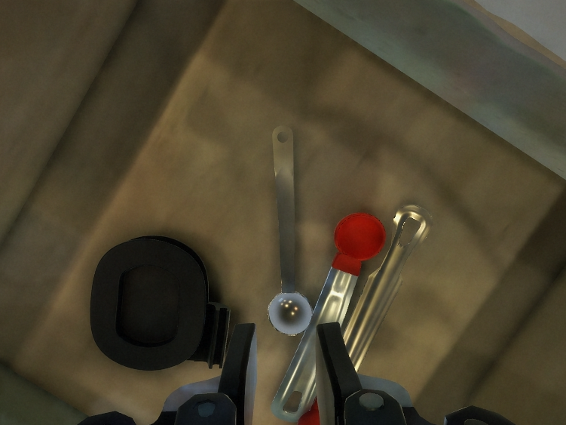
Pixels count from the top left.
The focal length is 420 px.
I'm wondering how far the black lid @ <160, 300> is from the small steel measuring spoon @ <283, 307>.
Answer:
60 mm
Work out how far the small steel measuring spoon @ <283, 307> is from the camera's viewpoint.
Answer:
211 mm
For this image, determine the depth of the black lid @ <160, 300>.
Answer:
201 mm
